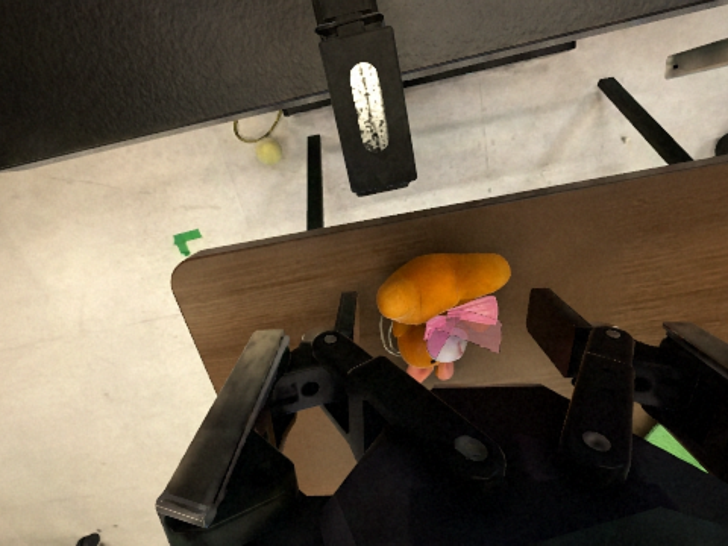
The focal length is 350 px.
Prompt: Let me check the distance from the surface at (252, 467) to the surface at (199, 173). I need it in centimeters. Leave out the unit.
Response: 92.1

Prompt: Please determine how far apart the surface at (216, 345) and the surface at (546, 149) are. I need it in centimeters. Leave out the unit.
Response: 87.8

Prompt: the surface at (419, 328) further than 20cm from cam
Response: no

